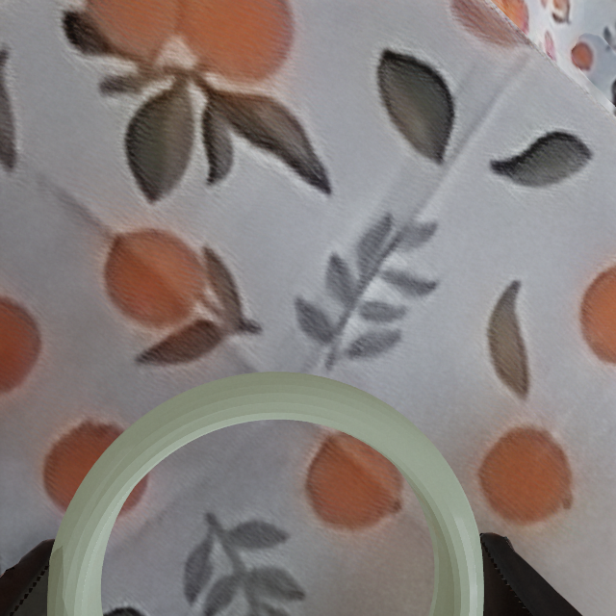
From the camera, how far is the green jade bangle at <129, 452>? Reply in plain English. From where the picture was taken, the green jade bangle at <129, 452> is about 81 mm away.
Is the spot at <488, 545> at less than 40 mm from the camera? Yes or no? No
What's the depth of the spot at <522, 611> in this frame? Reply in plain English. In this image, the depth of the spot at <522, 611> is roughly 73 mm.
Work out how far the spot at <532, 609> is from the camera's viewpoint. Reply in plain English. The spot at <532, 609> has a depth from the camera of 72 mm.
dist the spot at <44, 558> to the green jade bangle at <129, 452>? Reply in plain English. In the real scene, the spot at <44, 558> and the green jade bangle at <129, 452> are separated by 22 mm, point to point.
